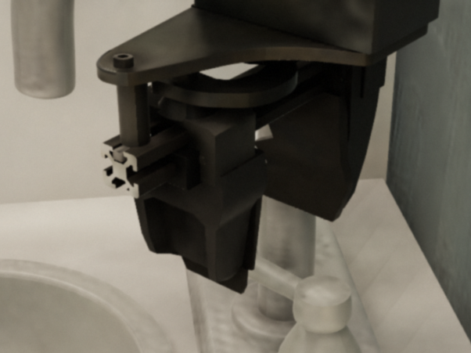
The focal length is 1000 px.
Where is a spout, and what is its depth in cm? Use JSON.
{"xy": [50, 30], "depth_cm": 30.4}
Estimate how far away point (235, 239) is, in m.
0.232
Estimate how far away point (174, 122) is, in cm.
21.3
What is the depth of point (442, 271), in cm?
38.6
